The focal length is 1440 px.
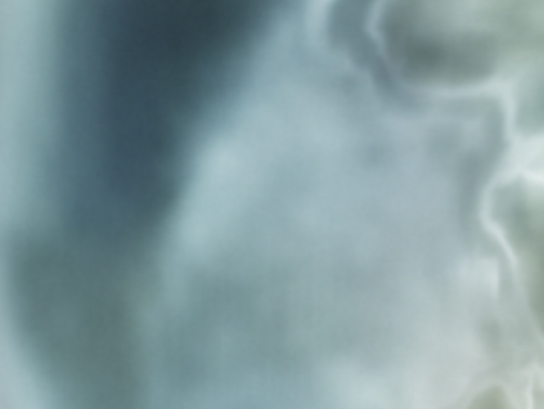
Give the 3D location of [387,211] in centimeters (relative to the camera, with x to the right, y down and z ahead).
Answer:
(0.7, 0.0, 9.2)

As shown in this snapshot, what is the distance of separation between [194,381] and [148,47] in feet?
0.07

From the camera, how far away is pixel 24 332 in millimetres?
102

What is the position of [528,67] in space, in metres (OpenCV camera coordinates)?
(0.016, -0.008, 0.089)

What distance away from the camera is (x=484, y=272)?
0.303 ft

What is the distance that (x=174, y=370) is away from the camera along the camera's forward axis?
95 millimetres

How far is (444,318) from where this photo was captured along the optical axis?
93 mm

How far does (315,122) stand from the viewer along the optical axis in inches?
3.59

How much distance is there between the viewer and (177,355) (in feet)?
0.31

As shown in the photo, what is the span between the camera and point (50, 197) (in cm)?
9.9

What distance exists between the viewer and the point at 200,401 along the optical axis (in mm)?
96

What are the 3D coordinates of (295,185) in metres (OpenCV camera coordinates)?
(0.001, -0.001, 0.092)

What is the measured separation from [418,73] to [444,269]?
0.01m

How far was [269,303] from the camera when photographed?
9.4cm
